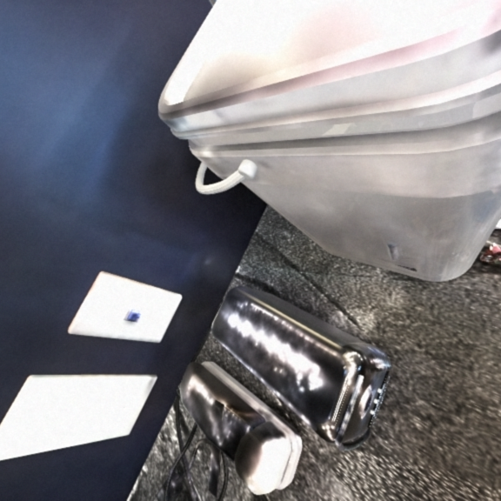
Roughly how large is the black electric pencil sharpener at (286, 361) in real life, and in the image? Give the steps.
True size ≈ 17.4 cm
Edge pixels: (212, 324), (379, 409)
Size in pixels = √((379 − 212)² + (409 − 324)²) = 187 px
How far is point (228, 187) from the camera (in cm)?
14.7
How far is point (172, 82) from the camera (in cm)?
15.9
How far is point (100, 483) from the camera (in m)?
0.32
